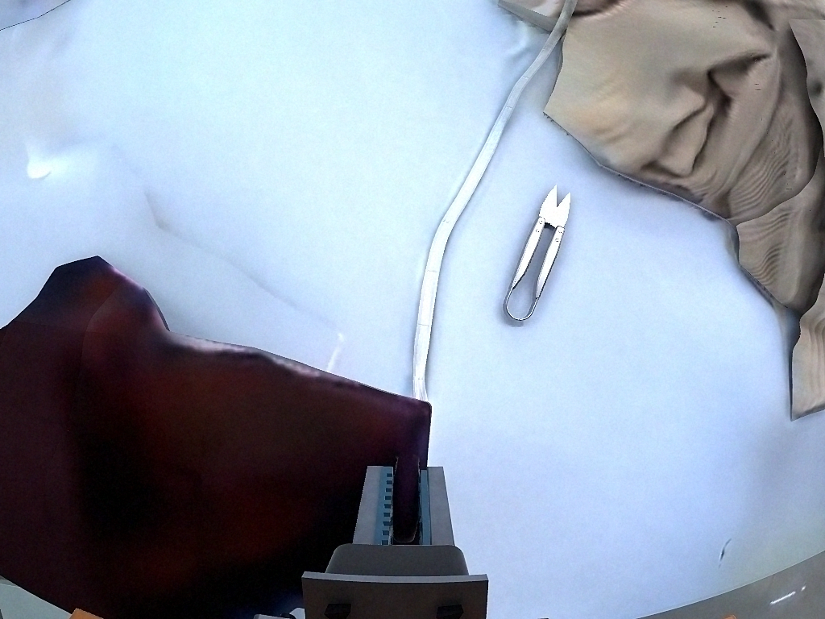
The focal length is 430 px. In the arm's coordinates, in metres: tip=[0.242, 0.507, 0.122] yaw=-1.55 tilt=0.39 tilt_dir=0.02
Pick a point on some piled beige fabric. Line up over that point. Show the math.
Piled beige fabric: pixel (729, 79)
Going straight down, the gripper lands at: (409, 427)
Gap right in the image ≈ 0.259 m
Gap up in the image ≈ 0.261 m
Image right, in the arm's axes = (cos(yaw), sin(yaw)) = (cos(-1.55), sin(-1.55)) = (0.021, -1.000)
Image up, in the arm's axes = (-sin(yaw), cos(yaw)) = (1.000, 0.021)
Move = gap right × image right + gap up × image up = 0.259 × (0.021, -1.000) + 0.261 × (1.000, 0.021) = (0.266, -0.254) m
New position = tip + move = (0.242, 0.507) + (0.266, -0.254) = (0.508, 0.253) m
Distance to move = √(0.266² + (-0.254)²) = 0.368 m
Lined up before the move (within 0.02 m)? 0.368 ≥ 0.02, so no
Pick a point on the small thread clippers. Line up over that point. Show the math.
Small thread clippers: pixel (553, 215)
Going straight down, the gripper lands at: (409, 427)
Gap right in the image ≈ 0.104 m
Gap up in the image ≈ 0.148 m
Image right, in the arm's axes = (cos(yaw), sin(yaw)) = (cos(-1.55), sin(-1.55)) = (0.021, -1.000)
Image up, in the arm's axes = (-sin(yaw), cos(yaw)) = (1.000, 0.021)
Move = gap right × image right + gap up × image up = 0.104 × (0.021, -1.000) + 0.148 × (1.000, 0.021) = (0.150, -0.101) m
New position = tip + move = (0.242, 0.507) + (0.150, -0.101) = (0.392, 0.406) m
Distance to move = √(0.150² + (-0.101)²) = 0.181 m
Lined up before the move (within 0.02 m)? 0.181 ≥ 0.02, so no
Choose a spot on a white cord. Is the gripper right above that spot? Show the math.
White cord: pixel (435, 252)
Going straight down, the gripper lands at: (409, 427)
Gap right in the image ≈ 0.018 m
Gap up in the image ≈ 0.119 m
Image right, in the arm's axes = (cos(yaw), sin(yaw)) = (cos(-1.55), sin(-1.55)) = (0.021, -1.000)
Image up, in the arm's axes = (-sin(yaw), cos(yaw)) = (1.000, 0.021)
Move = gap right × image right + gap up × image up = 0.018 × (0.021, -1.000) + 0.119 × (1.000, 0.021) = (0.119, -0.016) m
New position = tip + move = (0.242, 0.507) + (0.119, -0.016) = (0.361, 0.491) m
Distance to move = √(0.119² + (-0.016)²) = 0.120 m
Lined up (within 0.02 m)? 0.120 ≥ 0.02, so no
